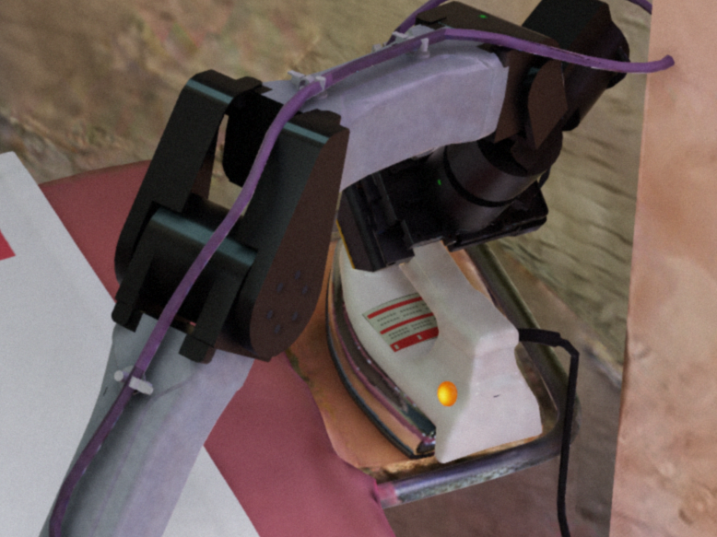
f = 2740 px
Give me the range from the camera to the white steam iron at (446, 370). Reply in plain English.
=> It's about 5.9 ft away.
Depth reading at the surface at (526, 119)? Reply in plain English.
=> It's roughly 5.2 ft from the lens.
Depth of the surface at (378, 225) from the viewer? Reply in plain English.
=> The camera is 5.7 ft from the surface at (378, 225).
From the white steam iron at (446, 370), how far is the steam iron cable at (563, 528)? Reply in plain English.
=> Around 0.5 ft.
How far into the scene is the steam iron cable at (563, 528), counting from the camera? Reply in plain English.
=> Its depth is about 6.2 ft.
